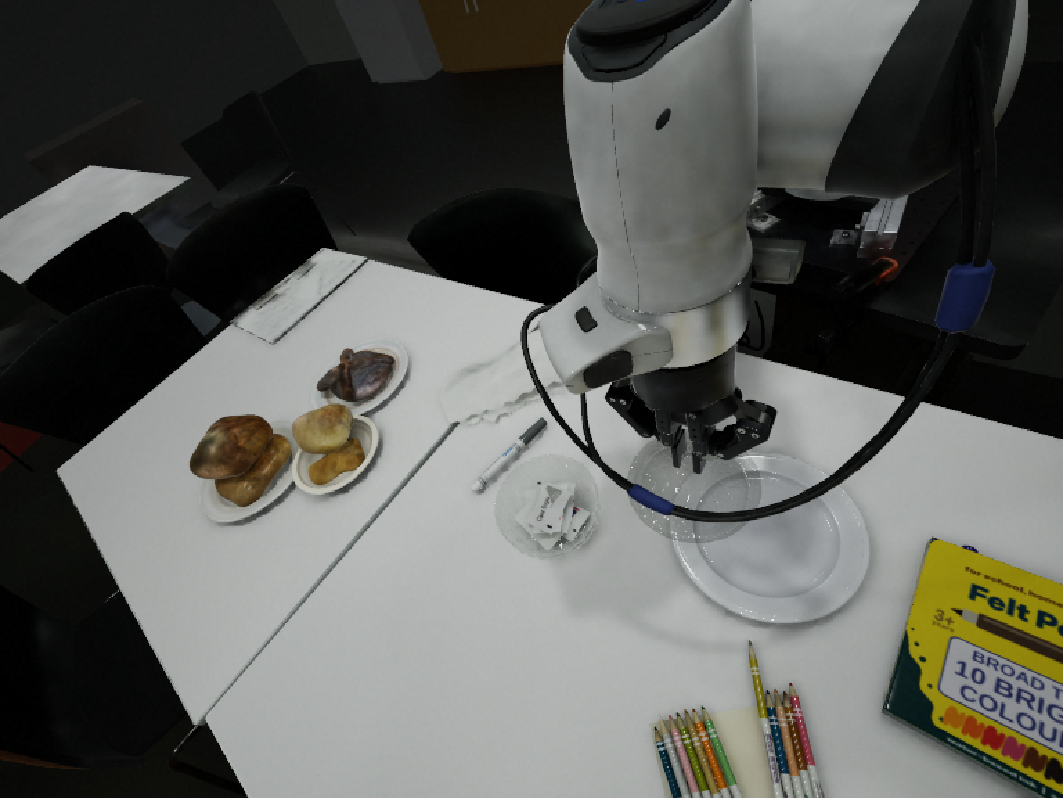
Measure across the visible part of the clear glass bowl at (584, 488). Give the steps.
True size ≈ 12.6 cm
Edges: (495, 507), (600, 507)
Apparent size = 600 − 495 = 105 px
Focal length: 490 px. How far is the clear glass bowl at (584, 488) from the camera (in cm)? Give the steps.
Distance from the camera = focal length × true size ÷ apparent size = 490 × 12.6 ÷ 105 = 58.8 cm
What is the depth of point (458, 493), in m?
0.669
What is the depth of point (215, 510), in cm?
76.6
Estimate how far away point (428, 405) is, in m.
0.796
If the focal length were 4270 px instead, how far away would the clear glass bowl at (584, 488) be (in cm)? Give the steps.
Distance from the camera = focal length × true size ÷ apparent size = 4270 × 12.6 ÷ 105 = 512.4 cm
